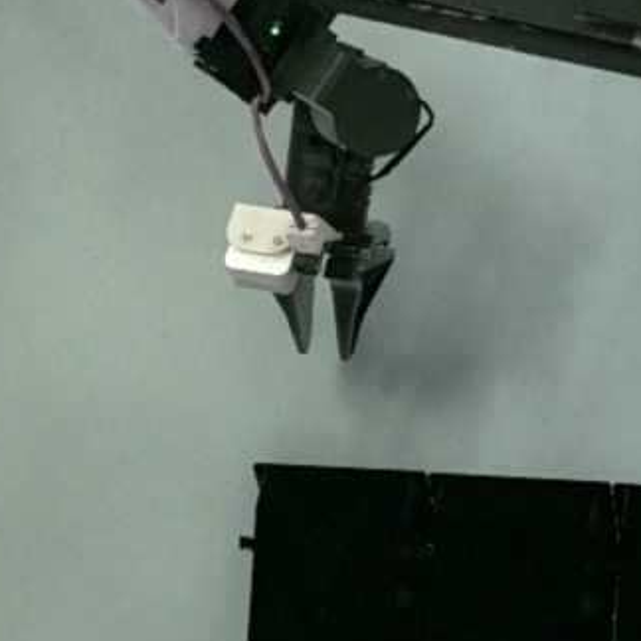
Query: is the camera less than 90 centimeters away from the point at column 463, row 406
True or false?
Result: false
Query: Depth reading at the point at column 590, row 119 in cm? Answer in a sentence.
Result: The camera is separated from the point at column 590, row 119 by 176 centimeters.
Query: depth of the point at column 497, row 434
Give it in cm. Answer in a sentence.
Result: Along the camera's viewing axis, the point at column 497, row 434 is 175 centimeters out.
Query: What's the depth to the point at column 42, row 452 in cm? Answer in a sentence.
Result: The point at column 42, row 452 appears at a camera distance of 183 centimeters.
Query: From the camera, how far is the point at column 634, row 200 in cm? Answer in a sentence.
Result: The estimated depth of the point at column 634, row 200 from the camera is 174 centimeters.
Query: From the point at column 475, row 365, how far is the point at column 277, row 264 in cm? Answer in a sentence.
Result: Taking depth into account, the point at column 475, row 365 and the point at column 277, row 264 are 23 centimeters apart.
Query: Tell me if the point at column 475, row 365 is nearer to the camera than 74 centimeters. True or false?
Result: false
